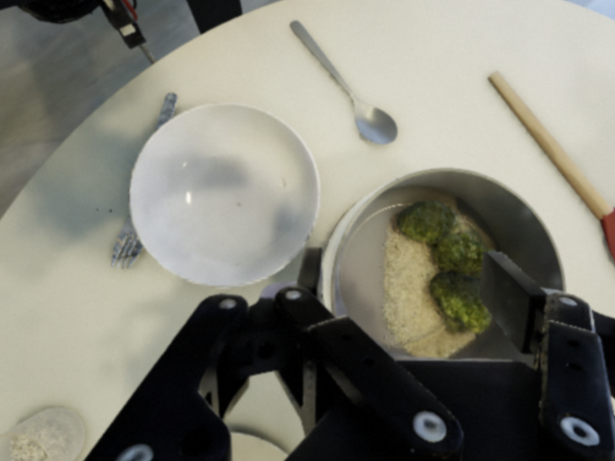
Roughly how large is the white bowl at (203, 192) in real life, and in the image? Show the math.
Real span ≈ 18.0 cm
Opposite edges: (128, 195), (320, 195)
Span in the image = 320 - 128 = 192 px
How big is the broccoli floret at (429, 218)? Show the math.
Real span ≈ 5.5 cm
Opposite edges: (404, 235), (448, 206)
Span in the image = sqrt((448 - 404)^2 + (235 - 206)^2) = 53 px
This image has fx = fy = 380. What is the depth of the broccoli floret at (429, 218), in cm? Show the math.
Depth = focal length * real span / span in the image = 380 * 5.5 / 53 = 39.4 cm
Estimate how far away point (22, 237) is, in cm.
38.9
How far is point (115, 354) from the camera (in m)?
0.383
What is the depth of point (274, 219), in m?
0.409
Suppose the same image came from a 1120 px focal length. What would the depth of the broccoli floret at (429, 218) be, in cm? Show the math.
Depth = focal length * real span / span in the image = 1120 * 5.5 / 53 = 116.2 cm
